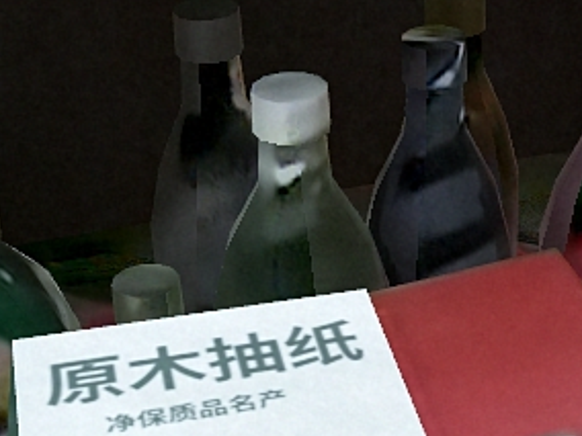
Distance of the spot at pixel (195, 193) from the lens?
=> ~0.752 metres
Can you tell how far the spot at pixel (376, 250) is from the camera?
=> ~0.718 metres
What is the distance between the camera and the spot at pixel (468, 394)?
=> ~0.593 metres
